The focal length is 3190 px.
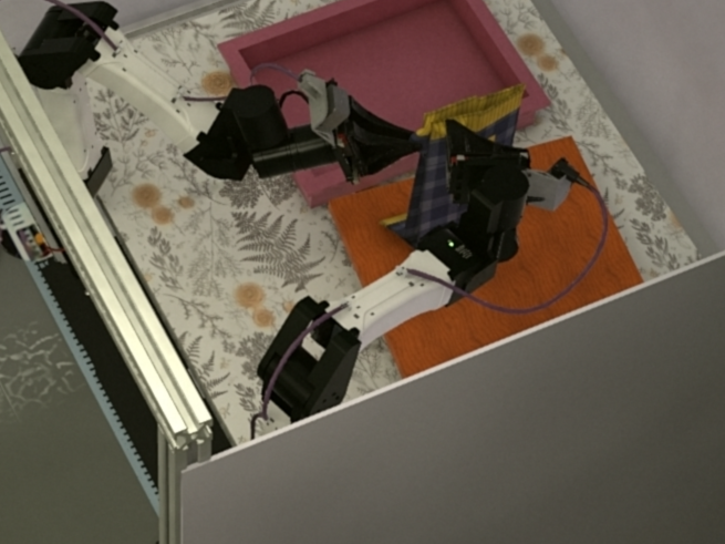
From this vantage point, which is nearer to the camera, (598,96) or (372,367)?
(372,367)

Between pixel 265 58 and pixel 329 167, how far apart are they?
0.202 m

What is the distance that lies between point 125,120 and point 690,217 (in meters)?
0.800

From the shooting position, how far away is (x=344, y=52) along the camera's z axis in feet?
14.930

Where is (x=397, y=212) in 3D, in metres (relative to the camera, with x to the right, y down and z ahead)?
(0.048, -0.081, 4.311)

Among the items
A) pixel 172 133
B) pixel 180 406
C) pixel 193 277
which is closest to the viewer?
pixel 180 406

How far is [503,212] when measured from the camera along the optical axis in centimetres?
385.2

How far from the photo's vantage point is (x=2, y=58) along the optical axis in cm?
325.9

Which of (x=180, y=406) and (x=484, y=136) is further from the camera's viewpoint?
(x=484, y=136)

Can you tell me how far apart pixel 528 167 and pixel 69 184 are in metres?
0.939

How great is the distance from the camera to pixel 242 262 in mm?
4341

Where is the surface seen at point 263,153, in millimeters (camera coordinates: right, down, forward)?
(-124, -149, 4021)

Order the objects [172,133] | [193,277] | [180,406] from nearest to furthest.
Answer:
[180,406], [172,133], [193,277]

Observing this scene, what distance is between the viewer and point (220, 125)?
405.2cm

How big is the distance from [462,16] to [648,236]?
446 millimetres

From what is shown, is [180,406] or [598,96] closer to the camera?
[180,406]

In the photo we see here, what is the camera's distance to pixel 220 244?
4.356m

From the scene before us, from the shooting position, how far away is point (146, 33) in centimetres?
457.5

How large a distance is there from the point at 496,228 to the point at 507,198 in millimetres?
54

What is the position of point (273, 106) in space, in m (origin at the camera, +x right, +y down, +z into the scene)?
(-0.110, -0.205, 3.968)

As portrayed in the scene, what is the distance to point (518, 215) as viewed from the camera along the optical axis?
152.37 inches

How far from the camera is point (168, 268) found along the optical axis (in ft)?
14.202

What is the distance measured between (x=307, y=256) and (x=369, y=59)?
353 mm
